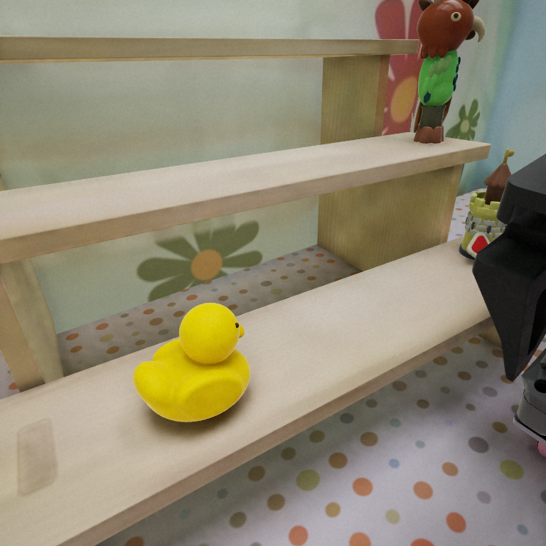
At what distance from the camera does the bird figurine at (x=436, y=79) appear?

226 millimetres

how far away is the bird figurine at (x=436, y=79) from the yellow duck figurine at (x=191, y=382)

220 millimetres

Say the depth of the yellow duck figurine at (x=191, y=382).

116 millimetres

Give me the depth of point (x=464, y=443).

178 millimetres

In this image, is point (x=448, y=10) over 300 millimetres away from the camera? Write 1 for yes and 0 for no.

0

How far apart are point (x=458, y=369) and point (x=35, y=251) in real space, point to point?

218 millimetres

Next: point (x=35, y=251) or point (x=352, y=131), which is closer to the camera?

point (x=35, y=251)

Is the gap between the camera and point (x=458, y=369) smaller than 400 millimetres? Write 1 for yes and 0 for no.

1

